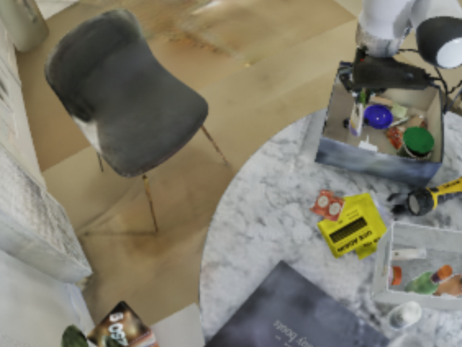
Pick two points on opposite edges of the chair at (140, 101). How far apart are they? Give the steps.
Actual size: about 44.4 cm
Opposite edges: (85, 136), (178, 79)
Apparent size = sqrt((178 - 85)^2 + (136 - 79)^2) = 109 px
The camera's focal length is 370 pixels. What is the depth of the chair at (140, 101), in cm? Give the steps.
Depth = focal length * actual size / apparent size = 370 * 44.4 / 109 = 150.7 cm
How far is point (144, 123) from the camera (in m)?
1.383
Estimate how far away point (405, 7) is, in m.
0.526
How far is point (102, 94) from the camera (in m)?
1.455
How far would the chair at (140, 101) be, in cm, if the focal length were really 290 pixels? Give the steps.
Depth = focal length * actual size / apparent size = 290 * 44.4 / 109 = 118.1 cm
